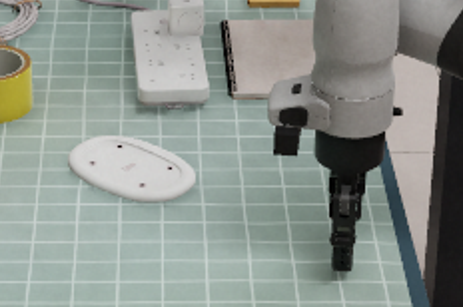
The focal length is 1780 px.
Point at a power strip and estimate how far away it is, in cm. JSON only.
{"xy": [178, 84], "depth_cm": 224.9}
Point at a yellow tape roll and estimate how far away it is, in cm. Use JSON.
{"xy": [4, 82], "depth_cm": 219.3}
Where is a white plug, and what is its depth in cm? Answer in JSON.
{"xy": [188, 18], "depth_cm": 235.7}
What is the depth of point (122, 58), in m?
2.37
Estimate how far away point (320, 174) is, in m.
2.11
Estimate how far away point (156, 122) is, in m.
2.22
